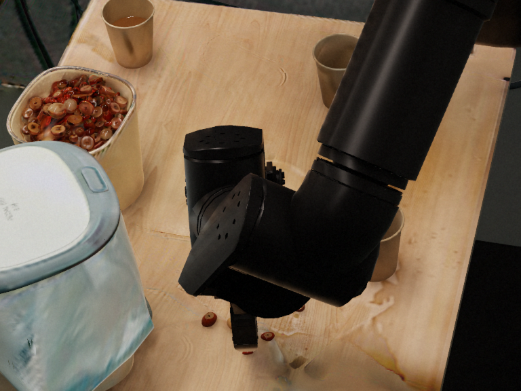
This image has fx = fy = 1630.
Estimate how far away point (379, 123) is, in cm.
123.8
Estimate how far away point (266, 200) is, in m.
1.282
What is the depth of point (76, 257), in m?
1.660
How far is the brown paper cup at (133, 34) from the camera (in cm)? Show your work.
True size ≈ 6.1 cm
Endpoints: (107, 34), (153, 34)
Size in the image = 153 − 107 = 46 px
Distance from the camera = focal length × true size ÷ size in the image = 1630 × 6.1 ÷ 46 = 216.2 cm
